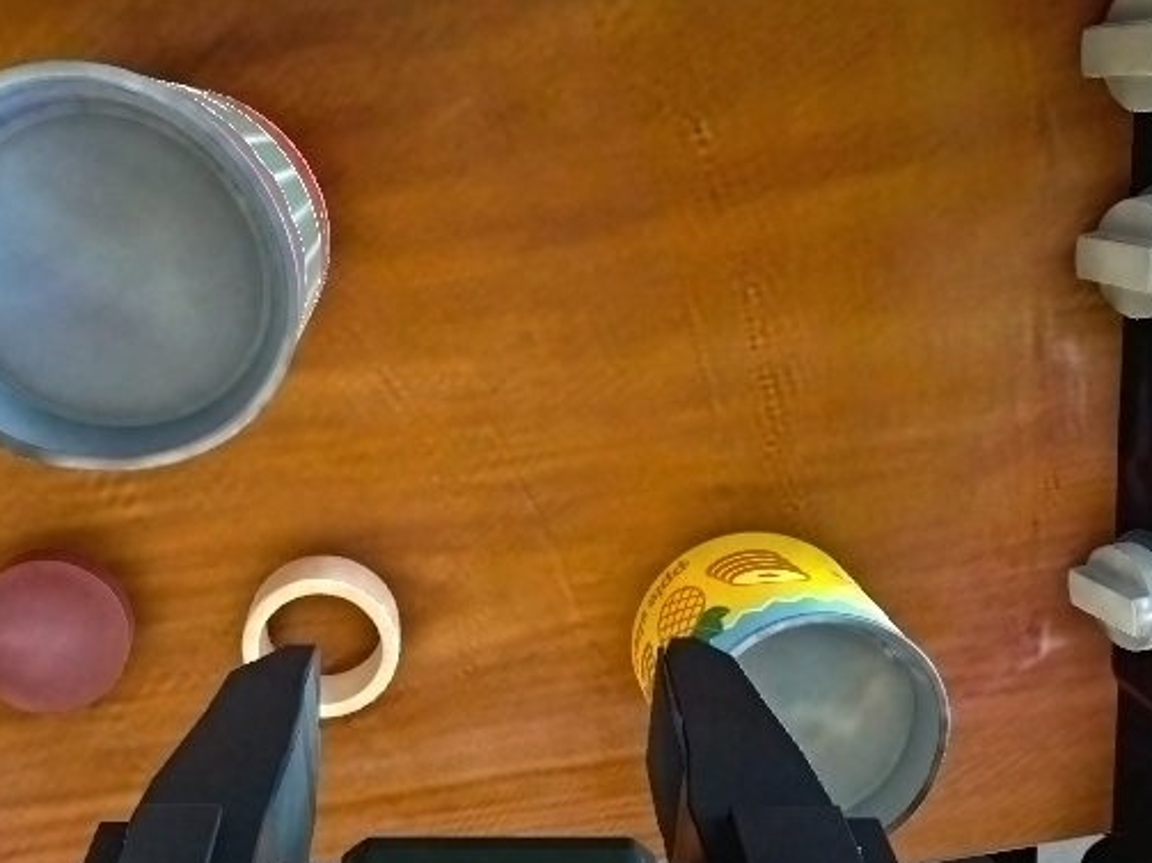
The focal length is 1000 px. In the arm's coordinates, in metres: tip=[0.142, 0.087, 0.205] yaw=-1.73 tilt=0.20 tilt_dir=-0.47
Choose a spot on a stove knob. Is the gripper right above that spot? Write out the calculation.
Stove knob: at (1127, 612)
Going straight down, the gripper lands at: (451, 465)
Offset right in the image ≈ 0.175 m
Offset up in the image ≈ -0.035 m
Image right, in the arm's axes = (cos(yaw), sin(yaw)) = (cos(-1.73), sin(-1.73)) = (-0.159, -0.987)
Image up, in the arm's axes = (-sin(yaw), cos(yaw)) = (0.987, -0.159)
Move = offset right · image right + offset up · image up = 0.175 · (-0.159, -0.987) + (-0.035) · (0.987, -0.159) = (-0.062, -0.167) m
New position = tip + move = (0.142, 0.087) + (-0.062, -0.167) = (0.080, -0.080) m
Length of the move = √((-0.062)² + (-0.167)²) = 0.178 m
Lined up (within 0.02 m)? 0.178 ≥ 0.02, so no
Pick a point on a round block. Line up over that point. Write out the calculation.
Round block: at (79, 644)
Going straight down, the gripper lands at: (451, 465)
Offset right in the image ≈ -0.098 m
Offset up in the image ≈ -0.042 m
Image right, in the arm's axes = (cos(yaw), sin(yaw)) = (cos(-1.73), sin(-1.73)) = (-0.159, -0.987)
Image up, in the arm's axes = (-sin(yaw), cos(yaw)) = (0.987, -0.159)
Move = offset right · image right + offset up · image up = -0.098 · (-0.159, -0.987) + (-0.042) · (0.987, -0.159) = (-0.026, 0.103) m
New position = tip + move = (0.142, 0.087) + (-0.026, 0.103) = (0.116, 0.190) m
Length of the move = √((-0.026)² + 0.103²) = 0.106 m
Already lined up (within 0.02 m)? 0.106 ≥ 0.02, so no
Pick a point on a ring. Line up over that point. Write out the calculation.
Ring: at (372, 596)
Going straight down, the gripper lands at: (451, 465)
Offset right in the image ≈ -0.021 m
Offset up in the image ≈ -0.031 m
Image right, in the arm's axes = (cos(yaw), sin(yaw)) = (cos(-1.73), sin(-1.73)) = (-0.159, -0.987)
Image up, in the arm's axes = (-sin(yaw), cos(yaw)) = (0.987, -0.159)
Move = offset right · image right + offset up · image up = -0.021 · (-0.159, -0.987) + (-0.031) · (0.987, -0.159) = (-0.027, 0.026) m
New position = tip + move = (0.142, 0.087) + (-0.027, 0.026) = (0.115, 0.113) m
Length of the move = √((-0.027)² + 0.026²) = 0.037 m
Already lined up (within 0.02 m)? 0.037 ≥ 0.02, so no
